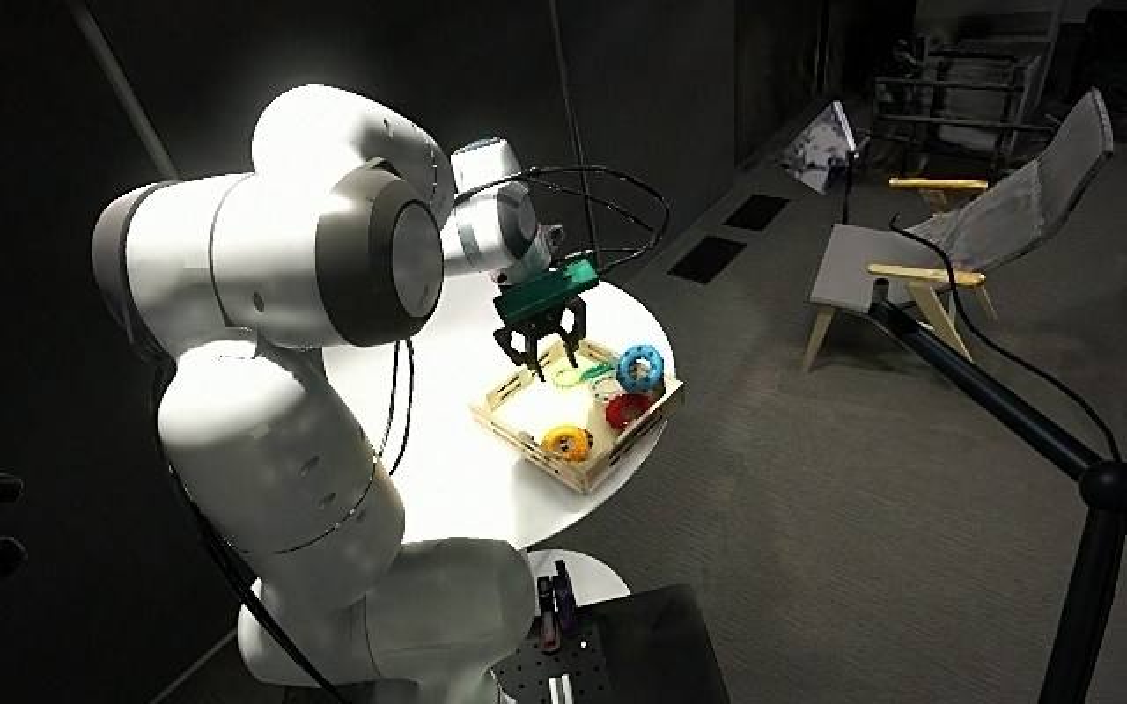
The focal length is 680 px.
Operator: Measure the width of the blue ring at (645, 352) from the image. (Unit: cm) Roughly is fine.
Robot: 9 centimeters
